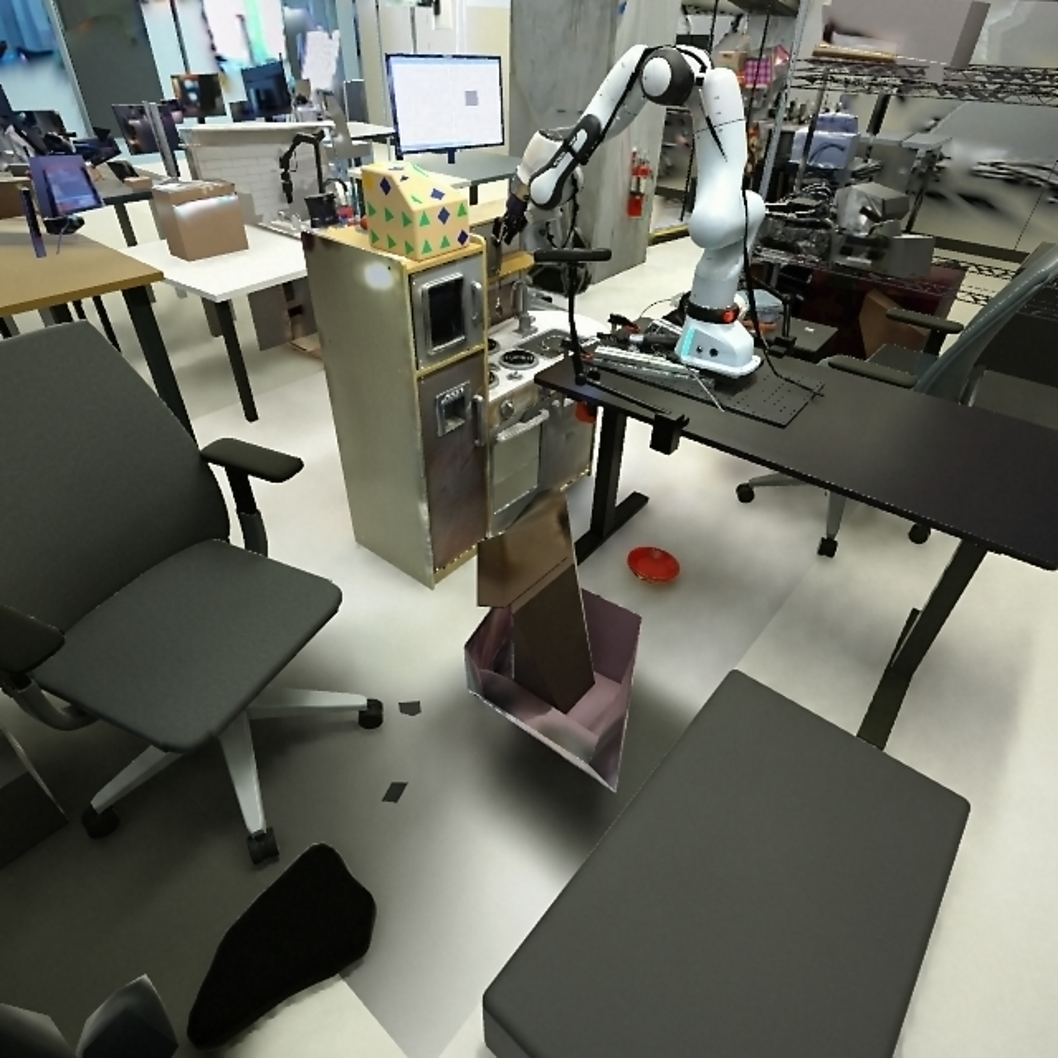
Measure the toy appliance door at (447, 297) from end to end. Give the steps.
Real size ~ 23.8 cm
Endpoints: (444, 262), (452, 356)
Size in pixels = sqrt((452 - 444)**2 + (356 - 262)**2) = 94 px
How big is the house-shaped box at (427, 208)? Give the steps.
Real size ~ 24.6 cm
Endpoints: (365, 216), (467, 204)
Size in pixels = sqrt((467 - 365)**2 + (216 - 204)**2) = 103 px
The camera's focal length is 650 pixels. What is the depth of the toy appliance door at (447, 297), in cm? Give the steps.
Distance = focal length * real size / size in pixels = 650 * 23.8 / 94 = 164.6 cm
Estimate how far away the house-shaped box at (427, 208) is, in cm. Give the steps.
Distance = focal length * real size / size in pixels = 650 * 24.6 / 103 = 155.2 cm
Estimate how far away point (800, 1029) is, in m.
1.02
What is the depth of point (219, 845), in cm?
145.2
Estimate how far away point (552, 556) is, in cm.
142.6
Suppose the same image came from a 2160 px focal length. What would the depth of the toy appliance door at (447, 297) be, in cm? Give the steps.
Distance = focal length * real size / size in pixels = 2160 * 23.8 / 94 = 546.9 cm
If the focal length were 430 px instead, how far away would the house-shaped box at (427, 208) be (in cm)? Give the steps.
Distance = focal length * real size / size in pixels = 430 * 24.6 / 103 = 102.7 cm
